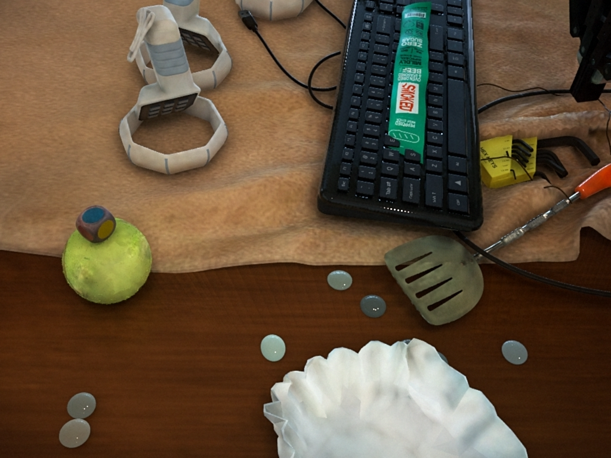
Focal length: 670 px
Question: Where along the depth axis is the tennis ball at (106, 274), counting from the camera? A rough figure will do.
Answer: ~19 in

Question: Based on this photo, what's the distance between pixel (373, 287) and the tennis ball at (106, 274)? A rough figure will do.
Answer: ~8 in

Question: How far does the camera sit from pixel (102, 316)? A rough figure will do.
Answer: ~20 in

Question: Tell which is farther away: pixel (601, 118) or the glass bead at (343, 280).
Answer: Pixel (601, 118)

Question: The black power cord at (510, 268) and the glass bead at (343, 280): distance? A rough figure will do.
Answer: ~5 in

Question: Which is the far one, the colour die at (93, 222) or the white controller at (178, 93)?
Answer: The white controller

